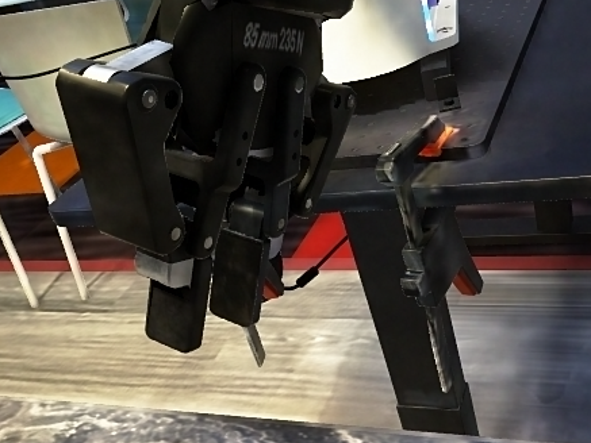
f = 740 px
viewer distance to pixel (355, 366): 1.6 metres
pixel (564, 389) camera depth: 1.4 metres
range pixel (273, 363) to pixel (553, 307): 0.6 metres
pixel (563, 250) z distance from camera: 1.7 metres
pixel (273, 363) depth from viewpoint: 1.7 metres
pixel (553, 307) depth from viewpoint: 1.6 metres
